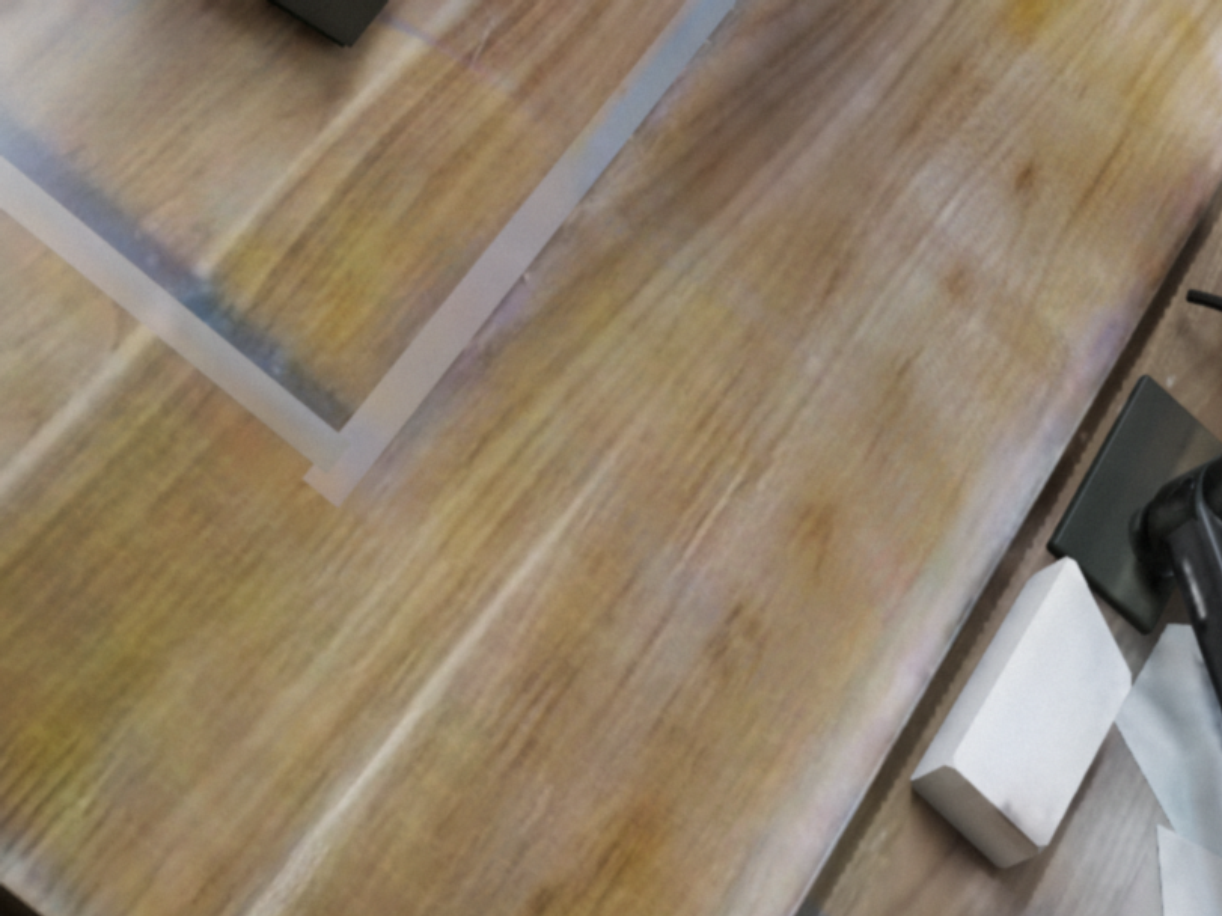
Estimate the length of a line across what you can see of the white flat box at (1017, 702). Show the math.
True span ≈ 6.7 cm
Edge pixels: (971, 675), (1097, 750)
Span in pixels = sqrt((1097 - 971)^2 + (750 - 675)^2) = 147 px
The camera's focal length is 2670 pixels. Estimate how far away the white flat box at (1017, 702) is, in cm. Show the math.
Depth = focal length * true span / span in pixels = 2670 * 6.7 / 147 = 121.7 cm
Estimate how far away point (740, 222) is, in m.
1.201
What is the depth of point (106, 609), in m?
0.974
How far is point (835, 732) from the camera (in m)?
1.125
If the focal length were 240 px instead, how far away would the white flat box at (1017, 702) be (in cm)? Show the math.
Depth = focal length * true span / span in pixels = 240 * 6.7 / 147 = 10.9 cm
